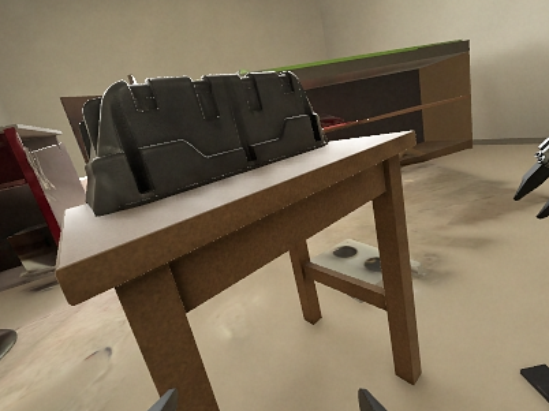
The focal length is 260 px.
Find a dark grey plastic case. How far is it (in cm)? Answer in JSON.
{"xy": [164, 146], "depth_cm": 28.6}
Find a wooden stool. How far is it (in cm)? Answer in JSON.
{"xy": [163, 275], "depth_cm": 18.7}
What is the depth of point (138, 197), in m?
0.270
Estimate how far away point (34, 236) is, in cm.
132.3
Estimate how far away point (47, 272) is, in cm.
128.1
